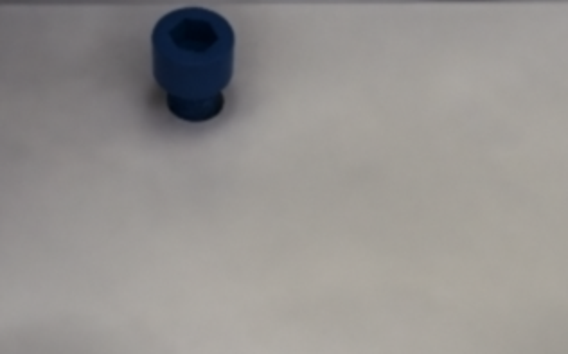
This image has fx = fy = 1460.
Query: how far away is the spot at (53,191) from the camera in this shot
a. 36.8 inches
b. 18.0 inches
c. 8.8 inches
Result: c
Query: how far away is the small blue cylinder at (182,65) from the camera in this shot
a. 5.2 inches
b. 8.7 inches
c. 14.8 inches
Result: b
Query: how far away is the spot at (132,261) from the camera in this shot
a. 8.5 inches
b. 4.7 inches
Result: a
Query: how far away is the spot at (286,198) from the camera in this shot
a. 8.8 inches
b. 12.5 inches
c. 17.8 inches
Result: a
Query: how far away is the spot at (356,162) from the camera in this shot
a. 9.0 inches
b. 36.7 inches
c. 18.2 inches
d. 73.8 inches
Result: a
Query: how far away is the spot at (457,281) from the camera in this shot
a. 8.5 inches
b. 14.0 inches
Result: a
